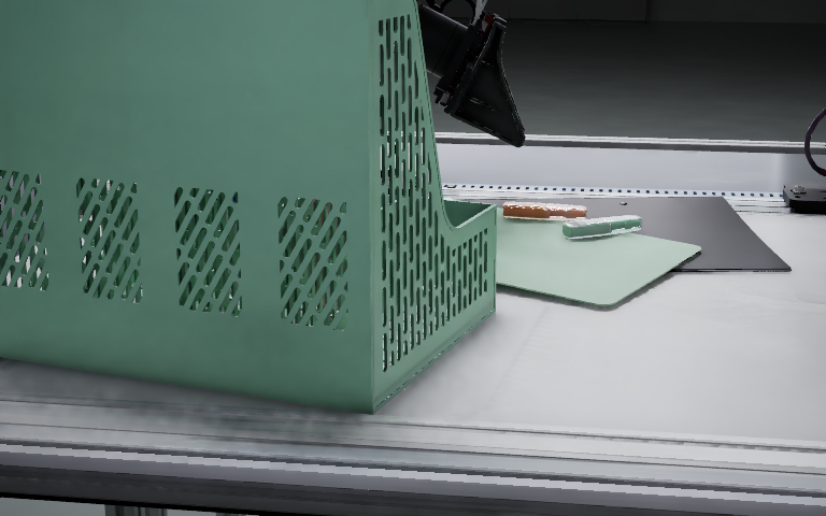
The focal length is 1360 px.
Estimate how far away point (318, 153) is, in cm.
87.9
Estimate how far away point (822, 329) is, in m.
1.09
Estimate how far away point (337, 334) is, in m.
0.91
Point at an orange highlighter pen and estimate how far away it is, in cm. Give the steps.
Position in the image: (540, 211)
Endpoints: (503, 210), (545, 210)
Size in pixels = 545 - 503 = 42 px
Physical size: about 4.3 cm
Depth = focal length * physical size / size in pixels = 1360 * 4.3 / 42 = 139.2 cm
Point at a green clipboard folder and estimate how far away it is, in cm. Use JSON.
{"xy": [580, 271], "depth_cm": 123.1}
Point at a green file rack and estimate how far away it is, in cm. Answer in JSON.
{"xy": [309, 98], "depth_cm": 87.2}
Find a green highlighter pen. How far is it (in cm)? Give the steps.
Position in the image: (579, 231)
Endpoints: (562, 231), (610, 225)
Size in pixels = sqrt((610 - 562)^2 + (231 - 225)^2) = 48 px
Physical size: about 4.8 cm
Depth = focal length * physical size / size in pixels = 1360 * 4.8 / 48 = 136.0 cm
